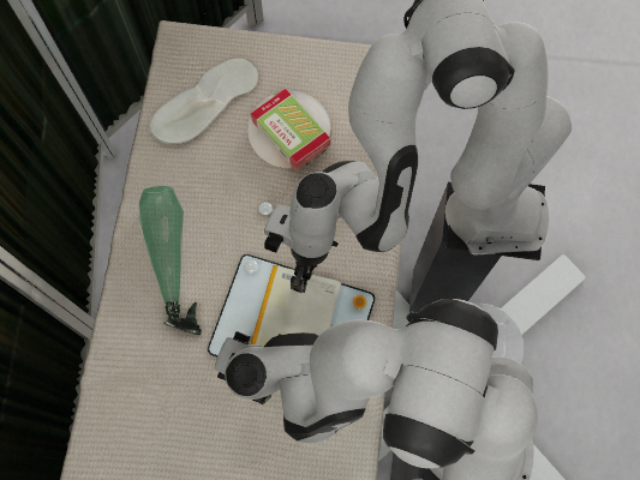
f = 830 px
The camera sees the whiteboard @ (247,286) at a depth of 176 cm.
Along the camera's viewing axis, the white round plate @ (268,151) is 185 cm out.
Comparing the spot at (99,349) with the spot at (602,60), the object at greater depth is the spot at (602,60).
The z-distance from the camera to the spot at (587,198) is 259 cm.
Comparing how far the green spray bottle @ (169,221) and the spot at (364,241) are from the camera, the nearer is the spot at (364,241).
